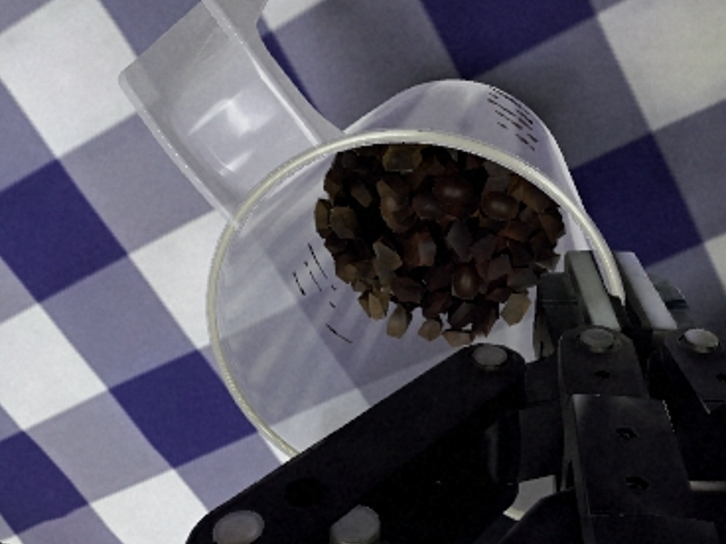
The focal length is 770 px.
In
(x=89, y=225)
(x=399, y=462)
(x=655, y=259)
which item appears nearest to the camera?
(x=399, y=462)

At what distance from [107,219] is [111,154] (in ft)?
0.078

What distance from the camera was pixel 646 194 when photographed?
233 millimetres

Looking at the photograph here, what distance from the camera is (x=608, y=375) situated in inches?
4.54

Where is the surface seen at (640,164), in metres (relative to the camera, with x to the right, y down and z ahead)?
(0.085, -0.033, 0.229)

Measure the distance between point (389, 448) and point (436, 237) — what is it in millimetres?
114

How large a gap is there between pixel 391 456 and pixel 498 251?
11.2cm

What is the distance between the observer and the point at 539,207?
0.188m

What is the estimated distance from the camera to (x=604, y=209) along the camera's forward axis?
9.34 inches

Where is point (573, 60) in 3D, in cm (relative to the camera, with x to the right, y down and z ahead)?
(6.2, -6.2, 22.0)

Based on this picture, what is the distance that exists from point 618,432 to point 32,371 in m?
0.263

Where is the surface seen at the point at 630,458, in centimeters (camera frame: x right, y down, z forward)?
(3.2, 2.2, 9.0)

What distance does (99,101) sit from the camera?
0.833 ft

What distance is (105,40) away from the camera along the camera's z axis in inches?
9.63

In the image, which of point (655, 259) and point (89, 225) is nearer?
point (655, 259)

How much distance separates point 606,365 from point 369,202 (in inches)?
3.95

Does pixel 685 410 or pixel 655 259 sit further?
pixel 655 259

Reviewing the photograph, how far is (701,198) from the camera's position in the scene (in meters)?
0.230

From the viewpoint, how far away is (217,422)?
11.85 inches

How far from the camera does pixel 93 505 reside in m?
0.331

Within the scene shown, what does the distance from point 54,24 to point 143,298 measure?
0.314 feet

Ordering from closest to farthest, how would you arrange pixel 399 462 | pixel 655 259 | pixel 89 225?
pixel 399 462
pixel 655 259
pixel 89 225
